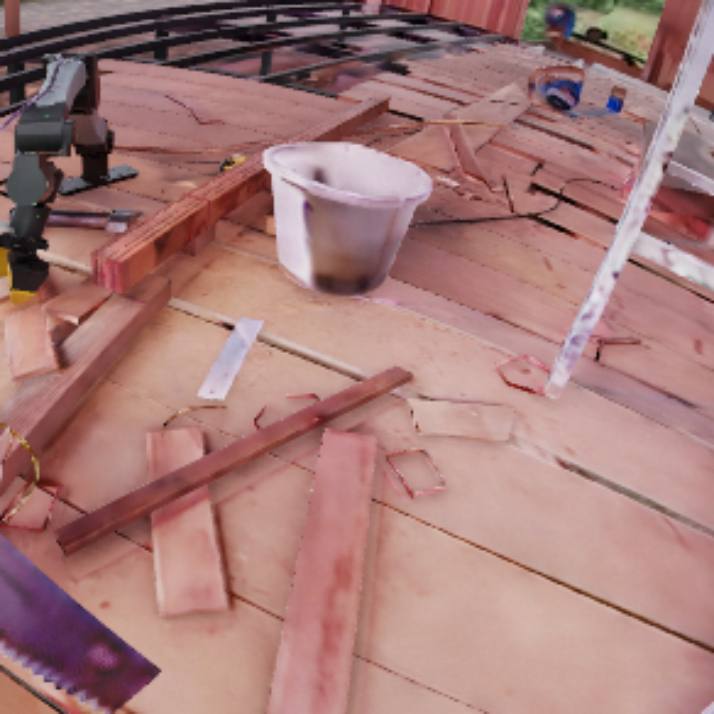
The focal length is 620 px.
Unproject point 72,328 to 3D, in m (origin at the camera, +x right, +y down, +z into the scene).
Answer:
(-0.433, -0.054, 0.886)

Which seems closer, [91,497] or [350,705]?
[350,705]

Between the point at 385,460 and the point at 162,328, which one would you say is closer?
the point at 385,460

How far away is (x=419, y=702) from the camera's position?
52.7 cm

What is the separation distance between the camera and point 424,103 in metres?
2.400

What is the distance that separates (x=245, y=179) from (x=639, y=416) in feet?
2.762

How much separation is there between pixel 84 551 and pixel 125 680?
39.8 centimetres

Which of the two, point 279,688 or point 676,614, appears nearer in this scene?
point 279,688

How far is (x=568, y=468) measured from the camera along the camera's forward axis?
0.852m

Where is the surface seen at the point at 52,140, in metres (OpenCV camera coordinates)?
(-0.421, -0.322, 0.778)

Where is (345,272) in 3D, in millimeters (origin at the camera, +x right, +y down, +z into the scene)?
(-18, -140, 1029)

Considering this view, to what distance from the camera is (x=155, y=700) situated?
0.481 m

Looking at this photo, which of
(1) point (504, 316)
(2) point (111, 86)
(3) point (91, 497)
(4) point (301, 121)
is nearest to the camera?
(3) point (91, 497)

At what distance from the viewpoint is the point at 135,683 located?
0.791 ft

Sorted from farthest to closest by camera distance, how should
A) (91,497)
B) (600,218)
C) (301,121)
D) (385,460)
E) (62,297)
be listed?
(301,121), (600,218), (62,297), (385,460), (91,497)

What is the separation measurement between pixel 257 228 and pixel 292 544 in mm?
753

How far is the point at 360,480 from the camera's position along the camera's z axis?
0.724 metres

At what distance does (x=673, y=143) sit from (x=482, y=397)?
18.94 inches

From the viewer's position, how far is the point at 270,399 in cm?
83.2

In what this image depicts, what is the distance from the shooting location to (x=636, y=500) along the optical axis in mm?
825

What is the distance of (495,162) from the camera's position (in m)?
1.910

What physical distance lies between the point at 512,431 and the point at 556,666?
14.33 inches

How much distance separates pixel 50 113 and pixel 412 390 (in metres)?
0.668
